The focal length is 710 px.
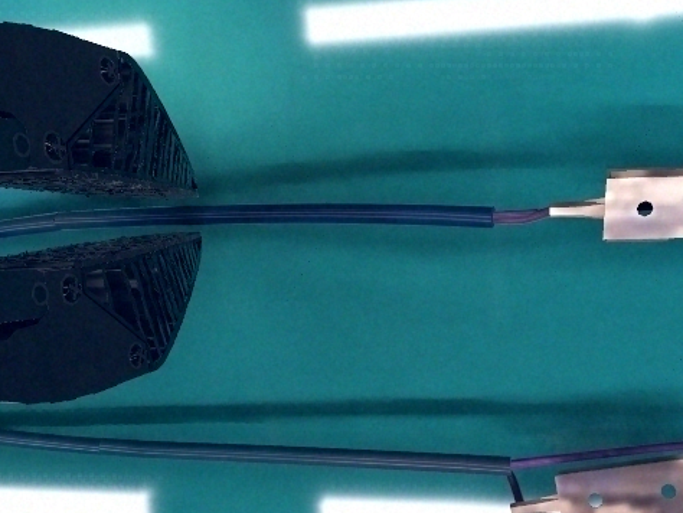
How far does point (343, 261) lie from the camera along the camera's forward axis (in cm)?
20.7

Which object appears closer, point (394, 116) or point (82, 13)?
point (394, 116)

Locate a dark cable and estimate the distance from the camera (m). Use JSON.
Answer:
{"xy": [643, 494], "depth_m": 0.164}

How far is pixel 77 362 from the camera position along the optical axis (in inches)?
5.23

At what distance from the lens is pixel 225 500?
0.733ft

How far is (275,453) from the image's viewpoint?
0.647ft

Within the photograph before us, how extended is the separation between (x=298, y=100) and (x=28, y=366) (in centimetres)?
11.3

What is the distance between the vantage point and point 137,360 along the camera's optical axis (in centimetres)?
15.0

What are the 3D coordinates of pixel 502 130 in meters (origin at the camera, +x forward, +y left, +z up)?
(0.193, -0.044, 0.034)

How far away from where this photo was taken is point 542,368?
0.20 m

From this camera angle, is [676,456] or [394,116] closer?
[676,456]

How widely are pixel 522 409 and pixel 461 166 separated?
7.2 cm

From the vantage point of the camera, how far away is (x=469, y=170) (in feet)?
0.64

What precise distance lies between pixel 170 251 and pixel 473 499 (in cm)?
11.2

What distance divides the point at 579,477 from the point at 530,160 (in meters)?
0.09

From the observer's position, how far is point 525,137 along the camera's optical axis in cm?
19.1

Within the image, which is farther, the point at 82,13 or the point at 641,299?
the point at 82,13

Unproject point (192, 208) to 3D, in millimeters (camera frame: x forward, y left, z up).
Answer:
(199, 40, 13)
